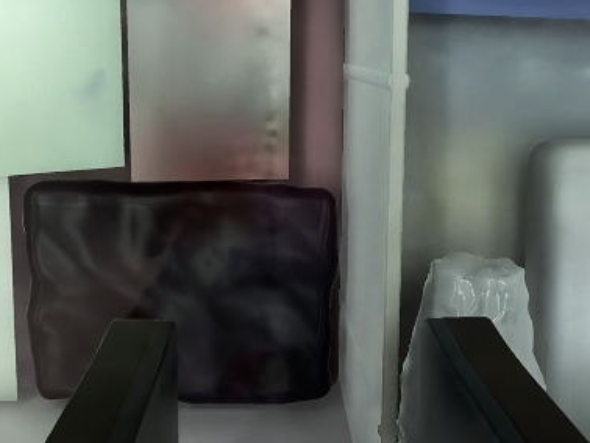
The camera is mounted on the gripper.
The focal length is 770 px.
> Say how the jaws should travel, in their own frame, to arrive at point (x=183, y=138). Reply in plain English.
1.7 cm to the left, 2.5 cm up and 4.2 cm forward to get there.
